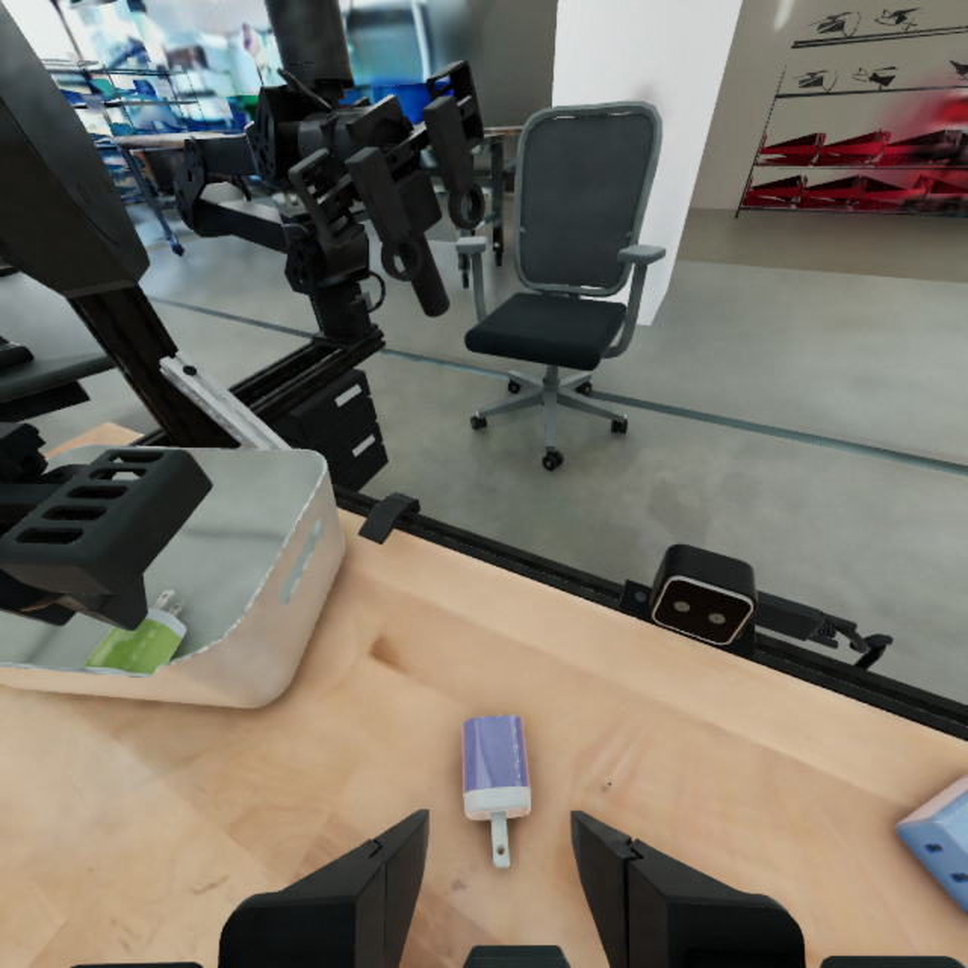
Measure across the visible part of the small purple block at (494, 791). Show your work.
True span ≈ 2.9 cm
Edges: (462, 791), (530, 791)
Span in pixels = 530 - 462 = 68 px
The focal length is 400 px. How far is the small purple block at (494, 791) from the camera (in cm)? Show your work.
Distance from the camera = focal length × true span / span in pixels = 400 × 2.9 / 68 = 17.1 cm
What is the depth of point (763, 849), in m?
0.173
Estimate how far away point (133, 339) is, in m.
0.300
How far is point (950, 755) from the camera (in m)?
0.195
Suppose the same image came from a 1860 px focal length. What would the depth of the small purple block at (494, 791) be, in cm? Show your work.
Distance from the camera = focal length × true span / span in pixels = 1860 × 2.9 / 68 = 79.3 cm
